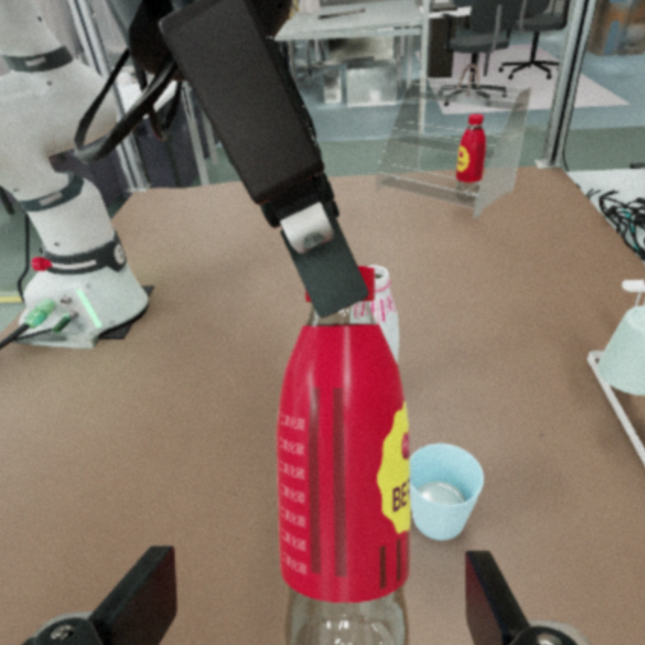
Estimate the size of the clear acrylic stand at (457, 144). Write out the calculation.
Actual size ≈ 31.6 cm
Endpoints: (389, 132), (519, 156)
Apparent size = √((519 - 389)² + (156 - 132)²) = 132 px
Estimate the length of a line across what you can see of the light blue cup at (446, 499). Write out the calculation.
Actual size ≈ 10.0 cm
Endpoints: (446, 444), (446, 540)
Apparent size = 540 - 444 = 96 px
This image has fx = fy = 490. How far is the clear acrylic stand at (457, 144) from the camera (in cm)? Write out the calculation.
Distance = focal length × actual size / apparent size = 490 × 31.6 / 132 = 117.3 cm
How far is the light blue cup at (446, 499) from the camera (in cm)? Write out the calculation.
Distance = focal length × actual size / apparent size = 490 × 10.0 / 96 = 51.0 cm
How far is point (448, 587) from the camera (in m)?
0.50
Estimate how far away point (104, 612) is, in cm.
11.4
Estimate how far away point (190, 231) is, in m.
1.17
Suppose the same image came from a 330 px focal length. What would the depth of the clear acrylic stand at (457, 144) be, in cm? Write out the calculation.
Distance = focal length × actual size / apparent size = 330 × 31.6 / 132 = 79.0 cm
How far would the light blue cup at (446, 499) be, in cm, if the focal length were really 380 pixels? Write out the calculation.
Distance = focal length × actual size / apparent size = 380 × 10.0 / 96 = 39.6 cm
